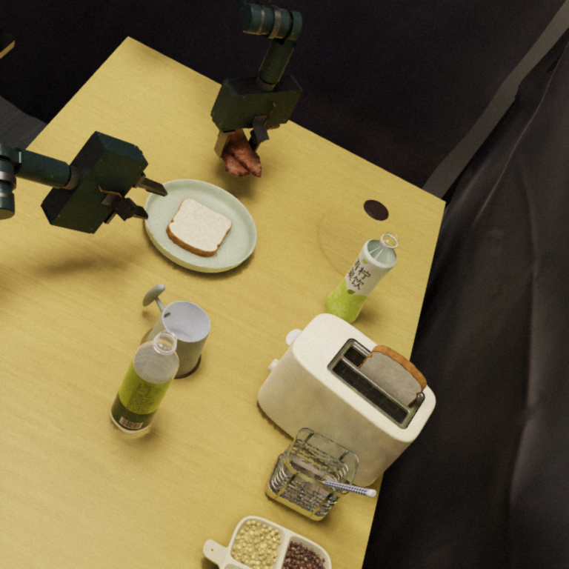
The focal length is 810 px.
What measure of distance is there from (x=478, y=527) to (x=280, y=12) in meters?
0.860

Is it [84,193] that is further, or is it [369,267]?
[369,267]

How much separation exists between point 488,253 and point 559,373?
1.568ft

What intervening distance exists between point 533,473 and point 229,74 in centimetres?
149.0

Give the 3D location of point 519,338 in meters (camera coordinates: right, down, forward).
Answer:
(0.407, 0.094, 1.406)

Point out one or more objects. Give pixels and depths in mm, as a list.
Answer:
- brown steak (230, 164): 1521 mm
- spoon (346, 487): 1142 mm
- white bottle (341, 301): 1458 mm

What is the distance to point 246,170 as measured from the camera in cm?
153.1

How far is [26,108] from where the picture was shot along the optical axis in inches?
101.28

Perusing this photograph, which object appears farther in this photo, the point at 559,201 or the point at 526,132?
the point at 526,132

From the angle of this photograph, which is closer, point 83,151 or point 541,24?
point 83,151

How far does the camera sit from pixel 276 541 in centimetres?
116.1

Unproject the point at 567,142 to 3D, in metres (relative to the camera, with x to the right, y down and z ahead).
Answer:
(0.553, -0.277, 1.584)

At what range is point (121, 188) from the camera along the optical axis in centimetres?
122.3

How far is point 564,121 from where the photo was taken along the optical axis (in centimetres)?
162.3

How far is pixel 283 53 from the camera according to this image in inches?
54.15

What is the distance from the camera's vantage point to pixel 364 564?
5.266 feet

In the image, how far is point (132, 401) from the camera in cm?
112.7

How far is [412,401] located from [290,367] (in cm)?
19.0
